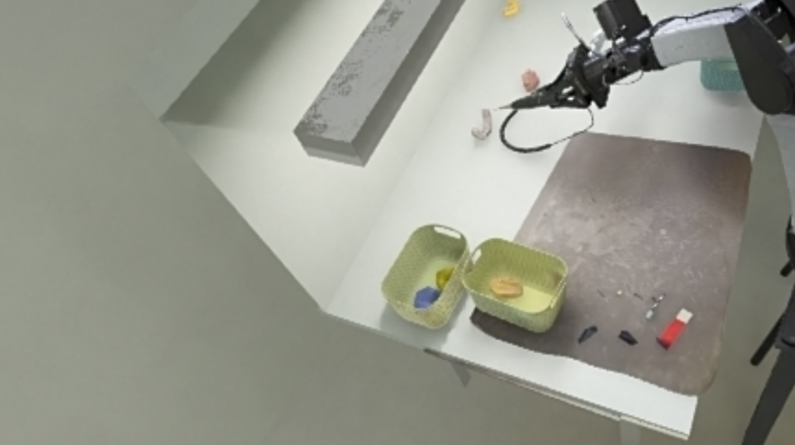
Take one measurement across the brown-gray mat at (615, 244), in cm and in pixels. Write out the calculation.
True size: about 37.5 cm
Endpoints: (525, 218), (733, 279)
Size in the image = sqrt((733 - 525)^2 + (279 - 218)^2) = 217 px
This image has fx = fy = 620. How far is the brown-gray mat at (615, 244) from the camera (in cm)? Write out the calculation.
Depth = focal length * true size / size in the image = 620 * 37.5 / 217 = 107.1 cm
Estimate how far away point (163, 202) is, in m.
1.34
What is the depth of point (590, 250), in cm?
110.0
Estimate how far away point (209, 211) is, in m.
1.45
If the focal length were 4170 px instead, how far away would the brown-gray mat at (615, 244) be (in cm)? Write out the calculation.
Depth = focal length * true size / size in the image = 4170 * 37.5 / 217 = 720.6 cm
